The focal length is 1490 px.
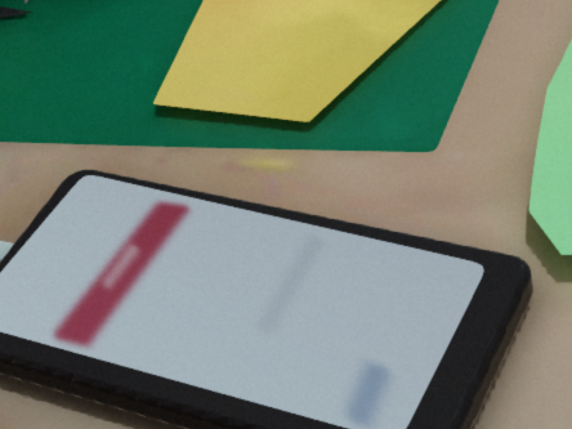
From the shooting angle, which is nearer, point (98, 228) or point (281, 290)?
point (281, 290)

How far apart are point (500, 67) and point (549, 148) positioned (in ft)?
0.19

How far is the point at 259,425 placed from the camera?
1.304 feet

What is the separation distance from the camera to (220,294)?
0.44 m

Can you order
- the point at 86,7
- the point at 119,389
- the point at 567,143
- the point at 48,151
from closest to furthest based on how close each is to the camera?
the point at 119,389, the point at 567,143, the point at 48,151, the point at 86,7

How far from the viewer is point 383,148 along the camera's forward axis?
49.3cm

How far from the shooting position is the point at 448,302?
41.6 cm

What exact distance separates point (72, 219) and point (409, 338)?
0.13m

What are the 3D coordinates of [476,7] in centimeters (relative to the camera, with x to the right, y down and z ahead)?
(6.8, -7.5, 54.2)

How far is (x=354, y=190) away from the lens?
0.48 meters

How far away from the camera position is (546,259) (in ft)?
1.44

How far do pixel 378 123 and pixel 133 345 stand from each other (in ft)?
0.41

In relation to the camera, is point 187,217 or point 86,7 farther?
point 86,7

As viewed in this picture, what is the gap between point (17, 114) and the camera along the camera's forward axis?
557 millimetres

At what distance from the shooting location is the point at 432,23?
540mm

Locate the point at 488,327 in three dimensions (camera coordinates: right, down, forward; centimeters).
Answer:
(5.5, 3.1, 40.6)
